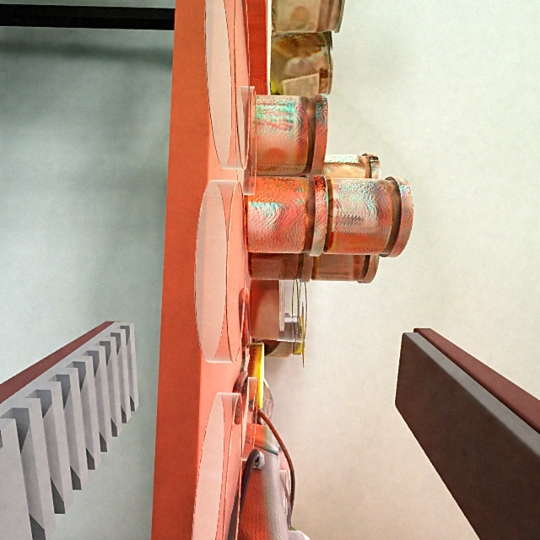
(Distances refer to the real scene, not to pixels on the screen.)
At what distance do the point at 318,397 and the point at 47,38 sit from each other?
1040mm

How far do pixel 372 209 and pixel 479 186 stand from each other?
0.581 metres

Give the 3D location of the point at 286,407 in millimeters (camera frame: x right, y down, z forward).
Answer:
(35, 296, 675)

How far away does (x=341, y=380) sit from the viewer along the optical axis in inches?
26.81

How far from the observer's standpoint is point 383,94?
739 mm

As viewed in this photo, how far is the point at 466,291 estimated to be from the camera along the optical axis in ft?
2.296

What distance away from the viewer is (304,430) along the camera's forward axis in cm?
67.1

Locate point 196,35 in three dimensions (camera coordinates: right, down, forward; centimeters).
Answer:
(-3.4, -10.7, 14.4)

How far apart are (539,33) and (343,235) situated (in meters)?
0.901

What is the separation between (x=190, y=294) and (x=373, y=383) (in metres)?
0.648

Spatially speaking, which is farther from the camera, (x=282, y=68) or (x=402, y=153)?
(x=402, y=153)

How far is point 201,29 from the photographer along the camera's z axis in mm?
144

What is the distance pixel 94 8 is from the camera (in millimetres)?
666

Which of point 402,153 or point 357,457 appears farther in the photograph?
point 402,153

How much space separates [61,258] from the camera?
27.54 inches

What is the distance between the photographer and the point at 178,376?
132 mm
